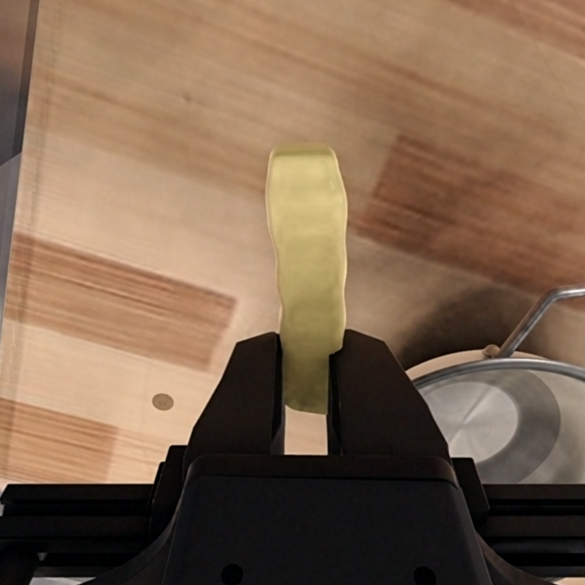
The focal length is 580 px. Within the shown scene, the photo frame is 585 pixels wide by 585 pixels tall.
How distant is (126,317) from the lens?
0.17m

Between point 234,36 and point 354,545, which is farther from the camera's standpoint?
point 234,36

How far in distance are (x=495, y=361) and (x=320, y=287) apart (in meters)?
0.06

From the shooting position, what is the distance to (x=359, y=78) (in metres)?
0.14

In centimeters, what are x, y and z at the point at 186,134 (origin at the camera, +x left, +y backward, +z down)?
(2.7, -14.7, -4.0)

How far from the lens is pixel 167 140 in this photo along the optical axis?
148 mm

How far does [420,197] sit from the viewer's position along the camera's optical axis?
15.5 centimetres

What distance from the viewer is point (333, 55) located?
0.450 ft

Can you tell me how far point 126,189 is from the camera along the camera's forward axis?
6.09 inches

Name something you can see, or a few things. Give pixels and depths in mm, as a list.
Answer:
- yellow block (301,232): 103 mm

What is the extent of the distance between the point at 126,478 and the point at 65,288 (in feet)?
0.25

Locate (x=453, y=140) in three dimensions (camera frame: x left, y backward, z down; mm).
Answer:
(-41, -147, -39)

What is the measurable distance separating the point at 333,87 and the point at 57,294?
0.324 ft

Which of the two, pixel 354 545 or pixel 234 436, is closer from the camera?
pixel 354 545

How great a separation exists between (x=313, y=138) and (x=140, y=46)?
1.85 inches

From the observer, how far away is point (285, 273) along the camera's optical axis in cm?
10.7

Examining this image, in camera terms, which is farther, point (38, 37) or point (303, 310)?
point (38, 37)

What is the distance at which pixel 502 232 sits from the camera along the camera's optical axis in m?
0.16
